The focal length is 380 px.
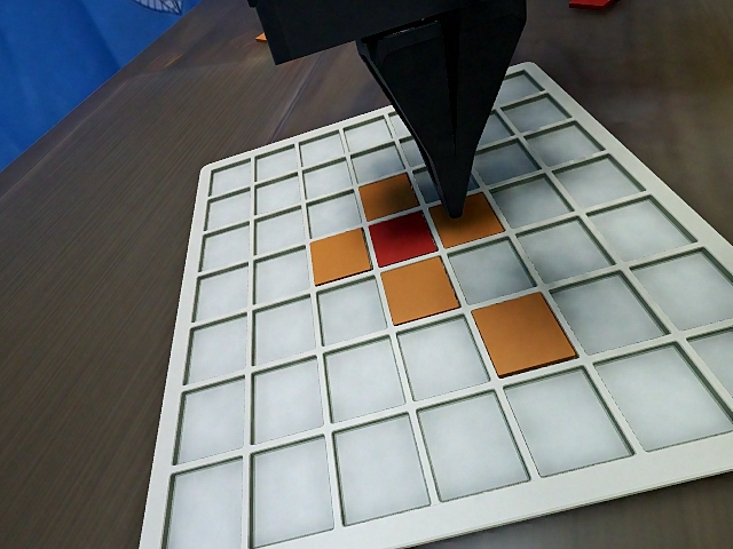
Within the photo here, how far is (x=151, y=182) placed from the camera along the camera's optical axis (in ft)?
0.857

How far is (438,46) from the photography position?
10.5 centimetres

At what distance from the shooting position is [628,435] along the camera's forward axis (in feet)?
0.348

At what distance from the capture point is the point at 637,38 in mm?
230

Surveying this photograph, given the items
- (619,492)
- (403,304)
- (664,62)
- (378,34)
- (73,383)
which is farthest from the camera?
(664,62)

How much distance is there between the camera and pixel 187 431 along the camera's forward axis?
5.54 inches

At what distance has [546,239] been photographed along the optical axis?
0.154 m

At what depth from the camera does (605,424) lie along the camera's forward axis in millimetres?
112

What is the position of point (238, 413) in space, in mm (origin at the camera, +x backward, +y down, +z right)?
(-140, 52, -48)

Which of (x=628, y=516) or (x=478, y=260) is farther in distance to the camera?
(x=478, y=260)

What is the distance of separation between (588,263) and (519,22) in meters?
0.088

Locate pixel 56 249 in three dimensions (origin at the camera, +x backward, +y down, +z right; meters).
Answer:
(-0.239, -0.016, -0.197)

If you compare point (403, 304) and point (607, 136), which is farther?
point (607, 136)

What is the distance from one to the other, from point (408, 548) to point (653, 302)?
11.1 cm

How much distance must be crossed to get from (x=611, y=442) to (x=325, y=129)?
0.211m

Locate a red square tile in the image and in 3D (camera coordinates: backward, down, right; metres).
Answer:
[415,238], at (-0.166, -0.016, 0.022)

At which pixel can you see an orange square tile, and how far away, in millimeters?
[388,193], 187 millimeters

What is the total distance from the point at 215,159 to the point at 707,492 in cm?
28.7

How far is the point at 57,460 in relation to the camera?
151 millimetres
